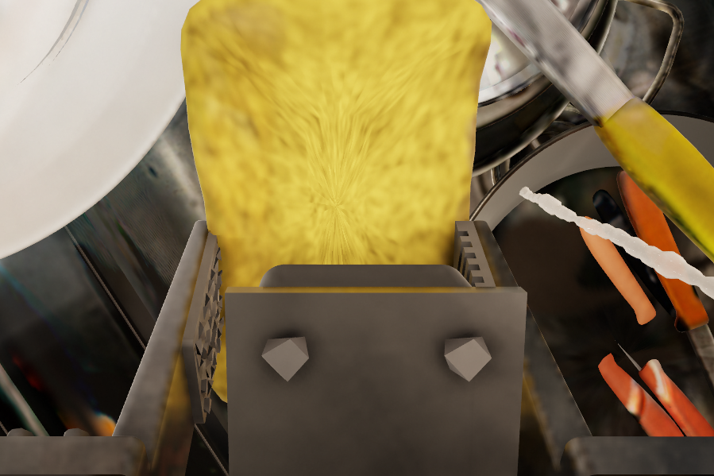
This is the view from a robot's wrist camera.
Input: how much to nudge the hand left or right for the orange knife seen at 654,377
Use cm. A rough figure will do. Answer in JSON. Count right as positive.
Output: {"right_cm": 19}
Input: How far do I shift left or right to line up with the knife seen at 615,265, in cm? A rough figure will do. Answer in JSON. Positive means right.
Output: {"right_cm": 17}
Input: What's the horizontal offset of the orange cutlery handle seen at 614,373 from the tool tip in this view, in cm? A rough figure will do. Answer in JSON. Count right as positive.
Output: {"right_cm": 17}
